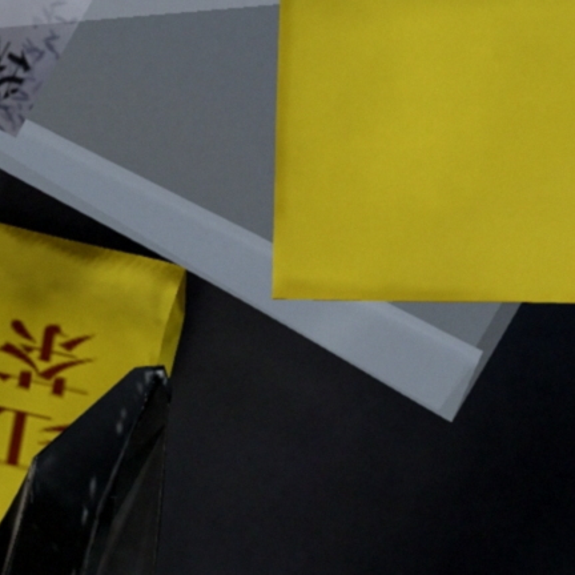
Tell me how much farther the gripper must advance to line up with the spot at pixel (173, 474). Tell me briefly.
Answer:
Something like 0.093 metres.
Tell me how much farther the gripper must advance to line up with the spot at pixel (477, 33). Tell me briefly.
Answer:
Something like 0.012 metres.
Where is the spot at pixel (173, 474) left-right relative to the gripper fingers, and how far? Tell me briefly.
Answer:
I'd say 0.068 metres to the left.
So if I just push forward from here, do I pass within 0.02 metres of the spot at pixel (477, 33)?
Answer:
No.
